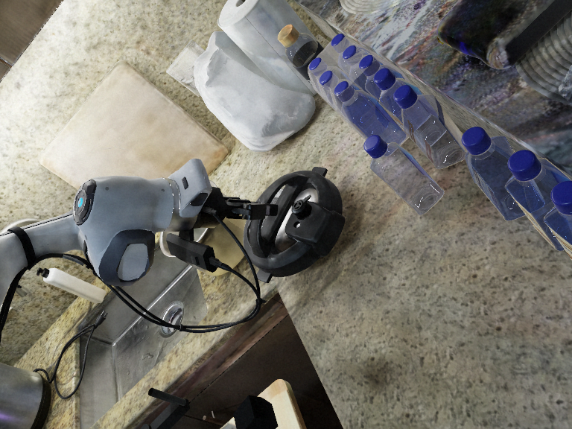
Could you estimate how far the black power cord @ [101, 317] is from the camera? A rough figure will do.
145 centimeters.
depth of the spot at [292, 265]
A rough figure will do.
90 centimeters.
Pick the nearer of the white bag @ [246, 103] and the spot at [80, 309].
The white bag @ [246, 103].
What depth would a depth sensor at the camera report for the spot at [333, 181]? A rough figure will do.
106 centimeters.
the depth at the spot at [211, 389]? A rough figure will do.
118 centimeters.
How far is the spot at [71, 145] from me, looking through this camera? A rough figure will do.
130 centimeters.
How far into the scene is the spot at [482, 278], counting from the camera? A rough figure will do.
74 centimeters.
